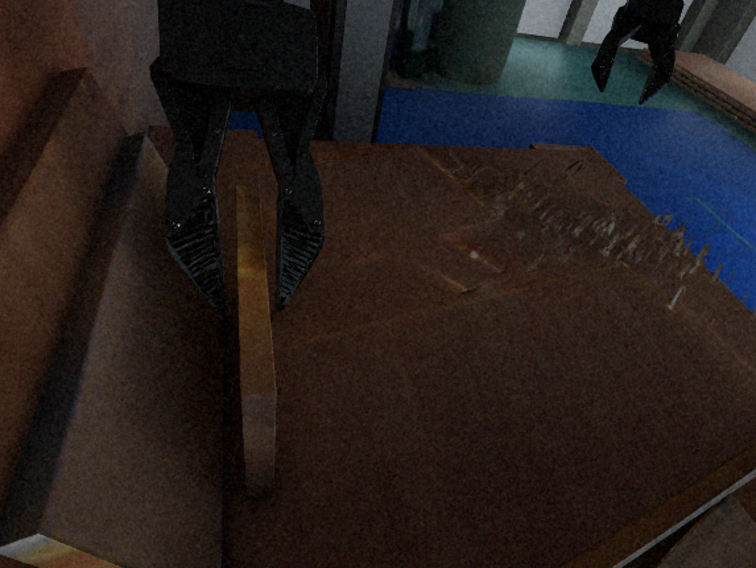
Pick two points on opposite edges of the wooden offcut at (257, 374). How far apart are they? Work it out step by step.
Physical size ≈ 19.4 cm
Opposite edges: (252, 183), (261, 496)
Size in the image = √((261 − 252)² + (496 − 183)²) = 313 px
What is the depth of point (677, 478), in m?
0.354
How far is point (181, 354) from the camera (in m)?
0.281
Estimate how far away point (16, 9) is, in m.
0.253
